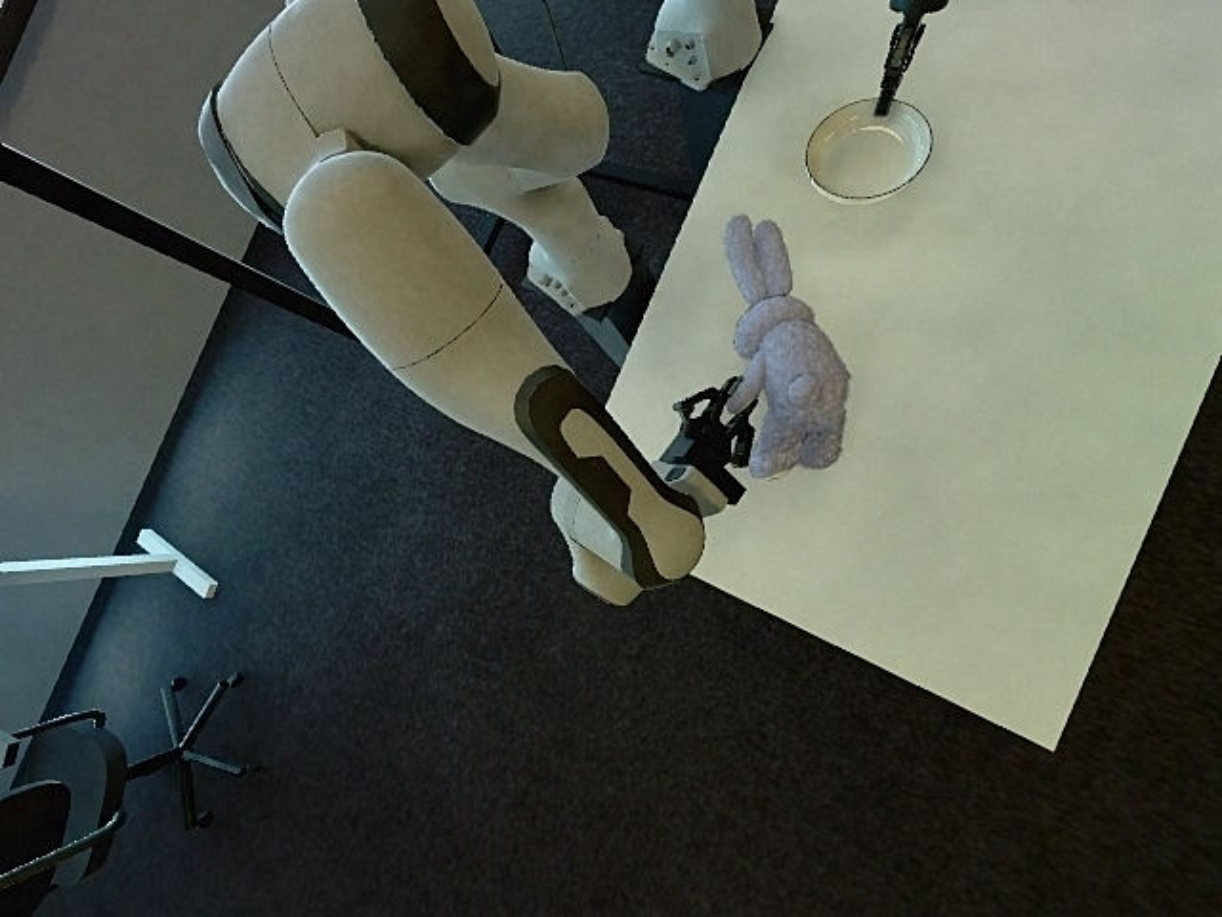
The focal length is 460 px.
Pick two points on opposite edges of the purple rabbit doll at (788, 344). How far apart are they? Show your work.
Physical size ~ 35.1 cm
Edge pixels: (786, 243), (791, 469)
Size in the image = sqrt((791 - 786)**2 + (469 - 243)**2) = 226 px
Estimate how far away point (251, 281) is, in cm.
108.5
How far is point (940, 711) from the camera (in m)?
1.27
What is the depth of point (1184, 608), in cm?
115.0
